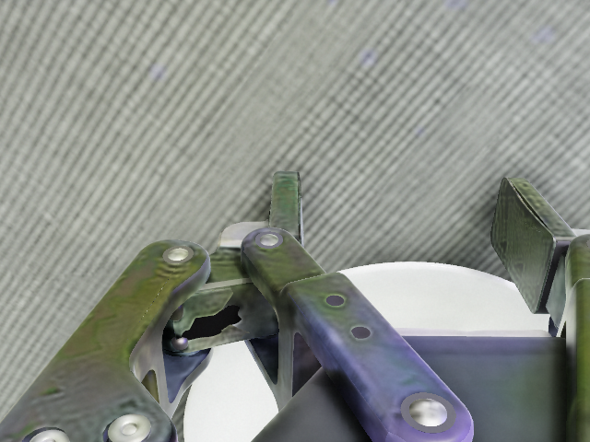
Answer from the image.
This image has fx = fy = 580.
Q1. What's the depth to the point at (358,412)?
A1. Roughly 7.9 centimetres

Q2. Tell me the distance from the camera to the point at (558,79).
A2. Roughly 15.4 centimetres

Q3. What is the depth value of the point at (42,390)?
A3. Roughly 8.2 centimetres

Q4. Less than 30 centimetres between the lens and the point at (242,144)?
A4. Yes

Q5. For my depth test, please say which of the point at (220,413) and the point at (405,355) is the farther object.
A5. The point at (220,413)

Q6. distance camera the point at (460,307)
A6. Roughly 17.5 centimetres

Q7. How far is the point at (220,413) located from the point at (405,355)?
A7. Roughly 12.7 centimetres

